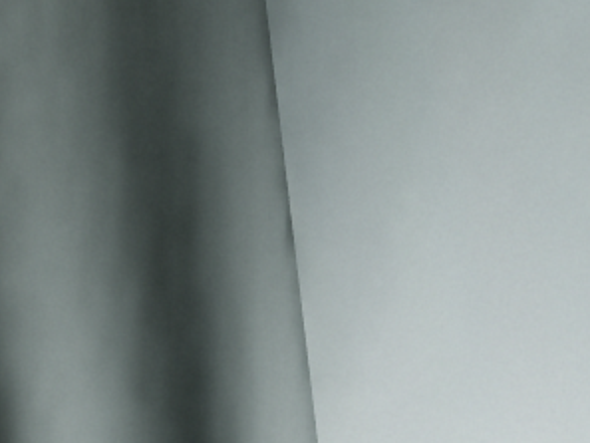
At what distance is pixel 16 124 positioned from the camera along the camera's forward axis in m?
0.083

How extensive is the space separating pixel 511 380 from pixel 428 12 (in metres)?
0.022

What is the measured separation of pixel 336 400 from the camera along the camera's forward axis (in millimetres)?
82

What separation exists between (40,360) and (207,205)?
0.055 feet

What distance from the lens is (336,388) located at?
0.081 m

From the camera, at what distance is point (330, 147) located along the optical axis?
0.076 meters

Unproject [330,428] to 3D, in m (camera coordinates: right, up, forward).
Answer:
(0.002, -0.013, 0.082)

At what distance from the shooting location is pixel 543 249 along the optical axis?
7.6 cm

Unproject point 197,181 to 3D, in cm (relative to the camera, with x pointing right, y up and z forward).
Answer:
(-0.6, 0.2, 8.2)

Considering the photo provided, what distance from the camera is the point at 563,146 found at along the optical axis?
0.073m

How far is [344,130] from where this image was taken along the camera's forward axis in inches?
2.98

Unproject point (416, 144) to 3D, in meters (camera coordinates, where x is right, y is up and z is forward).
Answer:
(0.007, 0.004, 0.075)

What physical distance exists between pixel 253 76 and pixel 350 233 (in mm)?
11

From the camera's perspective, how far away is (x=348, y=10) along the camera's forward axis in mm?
73

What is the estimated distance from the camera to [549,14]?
7.1cm
